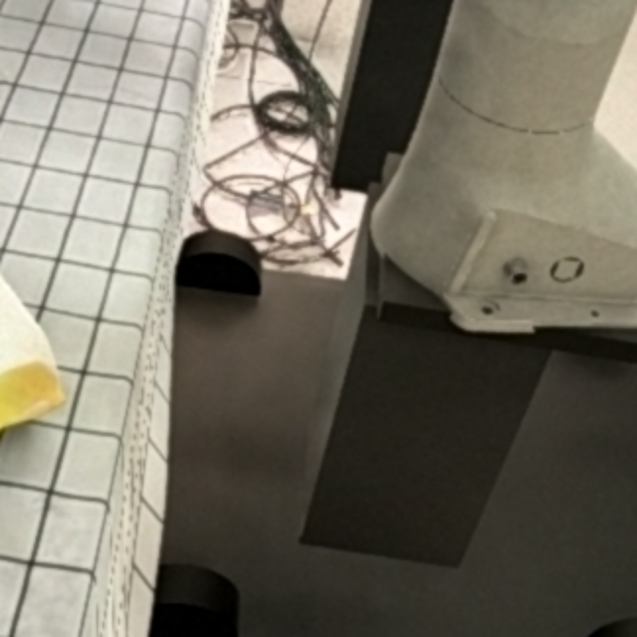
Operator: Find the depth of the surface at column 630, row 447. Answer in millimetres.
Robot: 1520 mm
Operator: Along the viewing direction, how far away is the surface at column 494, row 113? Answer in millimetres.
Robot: 777 mm
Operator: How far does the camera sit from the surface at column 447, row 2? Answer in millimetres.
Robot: 1258 mm
